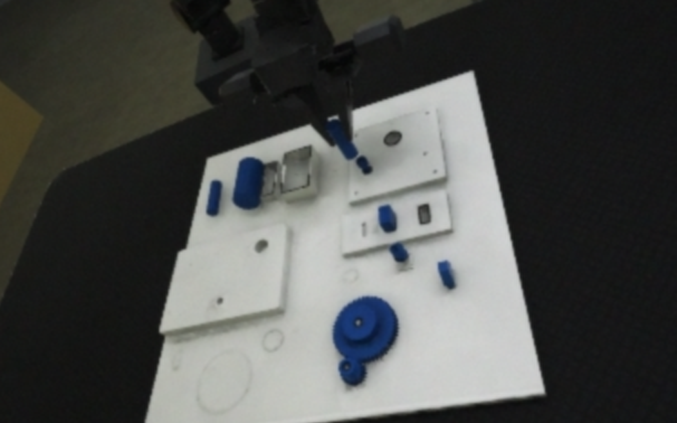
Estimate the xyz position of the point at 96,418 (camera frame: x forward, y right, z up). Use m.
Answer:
(0.565, -0.259, -0.223)

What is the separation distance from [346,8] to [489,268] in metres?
2.09

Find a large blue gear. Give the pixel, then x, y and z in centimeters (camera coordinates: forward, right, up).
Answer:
(379, 335), at (45.5, 3.6, -11.0)

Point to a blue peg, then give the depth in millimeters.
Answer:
(333, 131), 521 millimeters

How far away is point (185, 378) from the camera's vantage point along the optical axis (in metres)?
0.53

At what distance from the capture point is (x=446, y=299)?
0.46m

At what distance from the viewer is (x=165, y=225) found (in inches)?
27.87

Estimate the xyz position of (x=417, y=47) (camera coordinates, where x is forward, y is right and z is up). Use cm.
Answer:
(69.3, 10.7, 22.2)

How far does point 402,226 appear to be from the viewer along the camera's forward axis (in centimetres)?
51.3

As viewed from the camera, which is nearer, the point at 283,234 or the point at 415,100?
the point at 283,234

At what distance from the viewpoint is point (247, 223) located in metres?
0.63

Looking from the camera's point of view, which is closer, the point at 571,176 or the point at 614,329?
the point at 614,329

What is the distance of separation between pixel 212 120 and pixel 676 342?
669 mm

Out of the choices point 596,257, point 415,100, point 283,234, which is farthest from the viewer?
point 415,100

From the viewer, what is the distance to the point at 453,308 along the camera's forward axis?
1.475 feet

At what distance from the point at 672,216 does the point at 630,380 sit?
0.479ft

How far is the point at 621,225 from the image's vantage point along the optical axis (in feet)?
1.42

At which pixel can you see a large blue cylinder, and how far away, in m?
(248,199), 0.625 m

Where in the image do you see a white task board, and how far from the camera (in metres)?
[283,255], 0.554 metres

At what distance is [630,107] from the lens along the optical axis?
1.623 feet

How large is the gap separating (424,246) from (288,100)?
0.635ft
